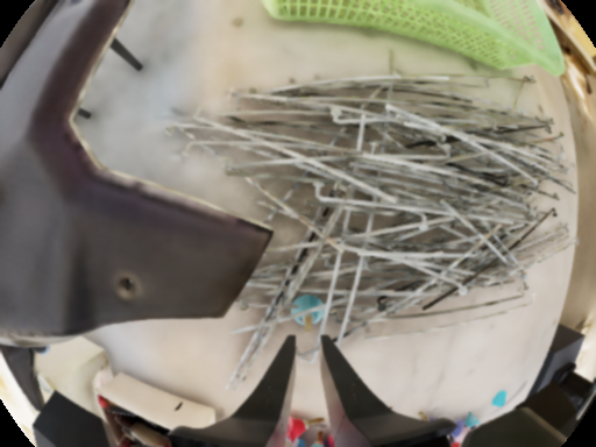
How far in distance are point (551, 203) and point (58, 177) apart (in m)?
0.359

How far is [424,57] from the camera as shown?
5.41 inches

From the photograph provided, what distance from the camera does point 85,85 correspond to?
0.066 metres

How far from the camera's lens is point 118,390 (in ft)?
0.408

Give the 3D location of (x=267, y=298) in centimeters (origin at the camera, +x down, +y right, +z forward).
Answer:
(4.9, -2.0, 14.8)

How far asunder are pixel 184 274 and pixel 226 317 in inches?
3.13

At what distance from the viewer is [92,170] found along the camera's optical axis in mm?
69

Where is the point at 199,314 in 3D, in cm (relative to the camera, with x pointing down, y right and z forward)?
(3.8, -4.1, 8.8)

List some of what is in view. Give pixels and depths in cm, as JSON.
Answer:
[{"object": "green plastic basket", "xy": [423, 18], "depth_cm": 12.8}]

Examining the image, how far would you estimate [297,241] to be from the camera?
146 mm

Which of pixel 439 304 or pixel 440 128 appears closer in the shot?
pixel 440 128

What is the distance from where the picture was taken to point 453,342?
0.486ft

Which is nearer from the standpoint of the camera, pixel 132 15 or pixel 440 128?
pixel 440 128

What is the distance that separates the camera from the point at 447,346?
0.486 ft

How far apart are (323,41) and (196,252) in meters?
0.164

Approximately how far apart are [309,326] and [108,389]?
186mm

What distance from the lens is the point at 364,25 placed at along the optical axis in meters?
0.129

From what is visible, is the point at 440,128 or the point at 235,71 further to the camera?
the point at 235,71
